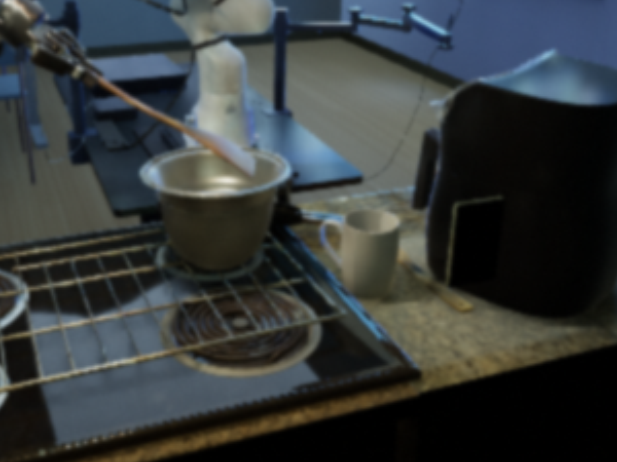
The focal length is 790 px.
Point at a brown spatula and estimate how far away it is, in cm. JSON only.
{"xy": [237, 157], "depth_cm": 125.7}
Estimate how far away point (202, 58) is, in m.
1.84
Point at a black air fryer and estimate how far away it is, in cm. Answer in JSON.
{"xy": [566, 152], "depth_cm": 111.7}
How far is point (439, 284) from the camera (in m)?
1.30
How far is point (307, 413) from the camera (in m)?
1.00
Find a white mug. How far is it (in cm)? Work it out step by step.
Location: (360, 276)
Opposite edges: (358, 209), (358, 297)
Size in the image = 297 - 209 = 88 px
True size ≈ 14.2 cm
Depth = focal length * true size / size in the image = 790 * 14.2 / 88 = 127.5 cm
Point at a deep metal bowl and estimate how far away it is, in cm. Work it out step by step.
Location: (196, 237)
Opposite edges: (166, 230), (269, 227)
Size in the image = sqrt((269 - 166)^2 + (230 - 227)^2) = 103 px
True size ≈ 16.2 cm
Depth = focal length * true size / size in the image = 790 * 16.2 / 103 = 124.3 cm
